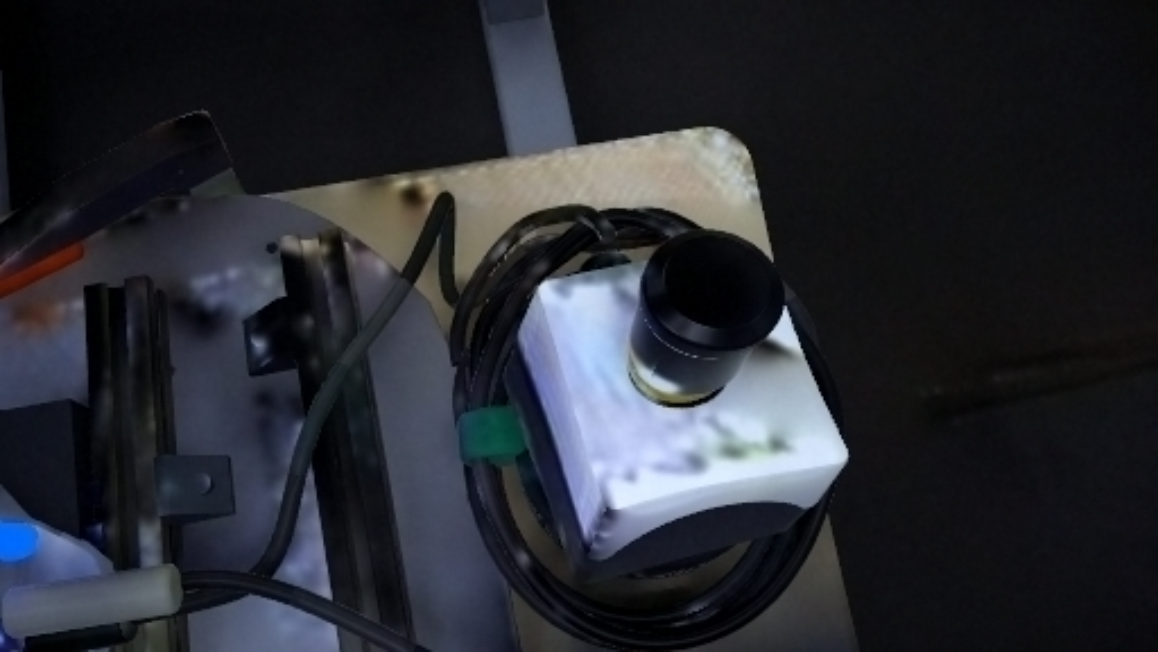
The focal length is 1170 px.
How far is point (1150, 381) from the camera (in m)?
1.218
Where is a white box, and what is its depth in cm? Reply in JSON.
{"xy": [686, 347], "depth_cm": 29.1}
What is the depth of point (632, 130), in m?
1.298
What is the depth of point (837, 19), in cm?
134.2
